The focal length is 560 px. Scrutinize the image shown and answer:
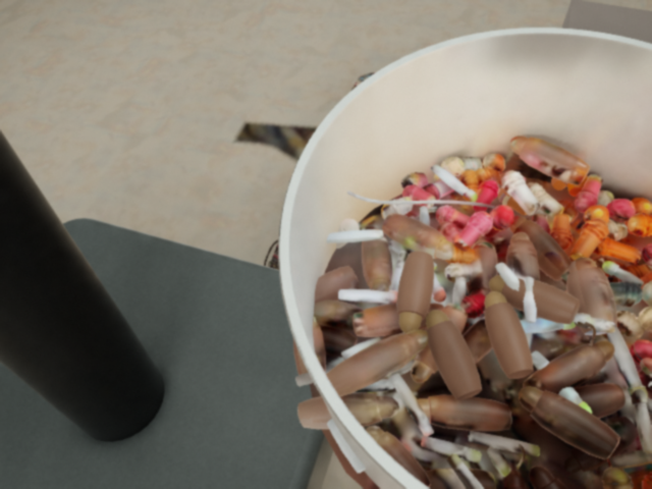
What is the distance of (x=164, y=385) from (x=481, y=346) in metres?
0.687

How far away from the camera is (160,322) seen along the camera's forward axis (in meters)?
0.882

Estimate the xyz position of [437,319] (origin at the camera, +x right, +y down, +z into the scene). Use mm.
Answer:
(44, 29, 218)

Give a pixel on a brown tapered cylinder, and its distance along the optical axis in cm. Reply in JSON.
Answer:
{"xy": [375, 367], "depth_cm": 20.9}

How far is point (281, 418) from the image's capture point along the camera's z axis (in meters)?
0.787

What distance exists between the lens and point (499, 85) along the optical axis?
0.239 metres

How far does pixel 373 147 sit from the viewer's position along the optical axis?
240mm

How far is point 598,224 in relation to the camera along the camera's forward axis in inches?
9.30

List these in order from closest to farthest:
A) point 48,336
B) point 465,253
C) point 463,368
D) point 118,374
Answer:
1. point 463,368
2. point 465,253
3. point 48,336
4. point 118,374

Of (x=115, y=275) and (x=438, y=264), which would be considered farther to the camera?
(x=115, y=275)

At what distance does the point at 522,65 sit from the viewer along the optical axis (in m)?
0.230

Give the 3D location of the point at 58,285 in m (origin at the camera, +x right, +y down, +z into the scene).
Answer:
(-0.249, 0.038, 0.520)

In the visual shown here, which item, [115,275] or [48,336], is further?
[115,275]

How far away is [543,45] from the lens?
0.722 ft

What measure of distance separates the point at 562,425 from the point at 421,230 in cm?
9.6

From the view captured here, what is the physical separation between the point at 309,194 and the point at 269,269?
0.744 meters

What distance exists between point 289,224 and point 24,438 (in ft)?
2.549

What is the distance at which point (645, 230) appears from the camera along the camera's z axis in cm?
23.7
